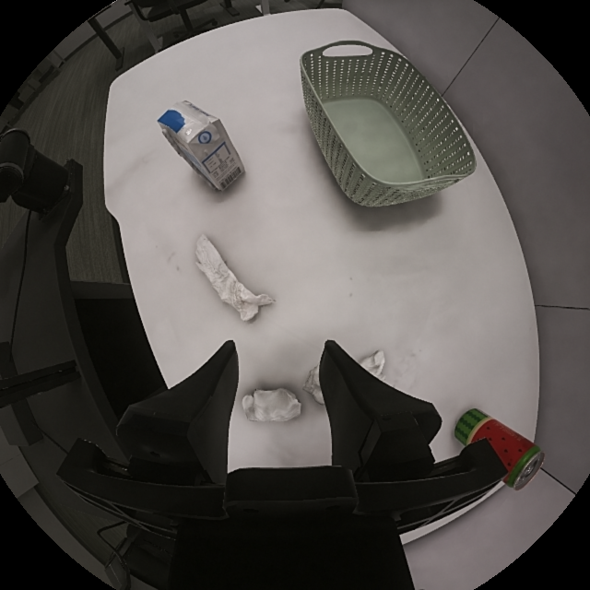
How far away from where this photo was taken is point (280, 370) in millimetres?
262

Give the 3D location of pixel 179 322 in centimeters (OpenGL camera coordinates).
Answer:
(-14.0, -3.3, -26.4)

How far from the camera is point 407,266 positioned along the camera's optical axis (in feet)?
0.85

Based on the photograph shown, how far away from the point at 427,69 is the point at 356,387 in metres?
0.52

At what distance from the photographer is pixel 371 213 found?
0.26 meters

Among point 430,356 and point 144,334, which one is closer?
point 430,356

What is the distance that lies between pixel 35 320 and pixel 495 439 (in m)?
0.73

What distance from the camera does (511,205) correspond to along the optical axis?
248 mm

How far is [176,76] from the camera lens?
267mm

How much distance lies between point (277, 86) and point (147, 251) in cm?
31.0

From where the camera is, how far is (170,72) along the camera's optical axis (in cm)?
26.7

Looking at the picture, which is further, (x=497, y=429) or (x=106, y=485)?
(x=497, y=429)

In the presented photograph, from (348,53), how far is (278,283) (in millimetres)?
443

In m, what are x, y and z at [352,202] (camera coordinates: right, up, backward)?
(0.068, 0.110, -0.262)

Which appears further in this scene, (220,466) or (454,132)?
(454,132)

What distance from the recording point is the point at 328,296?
10.30 inches

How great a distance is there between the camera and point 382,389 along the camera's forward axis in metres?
0.07
